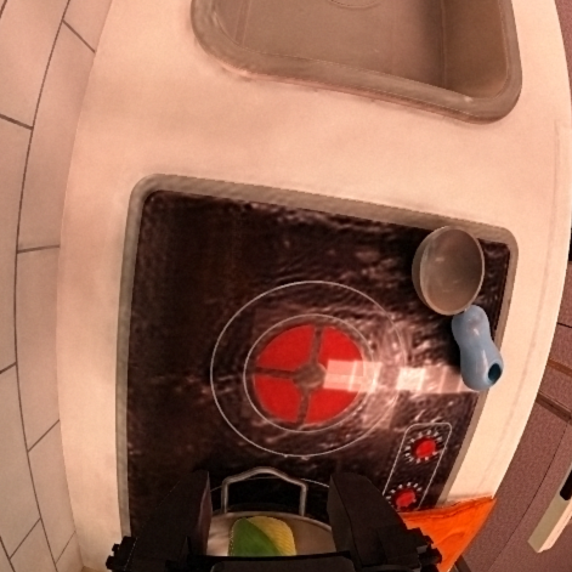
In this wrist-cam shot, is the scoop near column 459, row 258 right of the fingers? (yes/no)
Yes
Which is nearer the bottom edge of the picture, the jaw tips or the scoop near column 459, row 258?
The jaw tips are nearer the bottom of the picture than the scoop near column 459, row 258.
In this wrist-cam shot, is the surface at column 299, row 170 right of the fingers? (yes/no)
Yes
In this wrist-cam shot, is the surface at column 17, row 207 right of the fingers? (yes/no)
No
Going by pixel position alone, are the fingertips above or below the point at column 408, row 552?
The fingertips appear above the point at column 408, row 552 in the frame.
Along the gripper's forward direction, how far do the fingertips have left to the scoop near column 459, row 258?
Approx. 36mm.
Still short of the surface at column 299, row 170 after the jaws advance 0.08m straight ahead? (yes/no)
No
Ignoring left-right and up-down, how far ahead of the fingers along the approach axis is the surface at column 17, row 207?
10mm ahead.
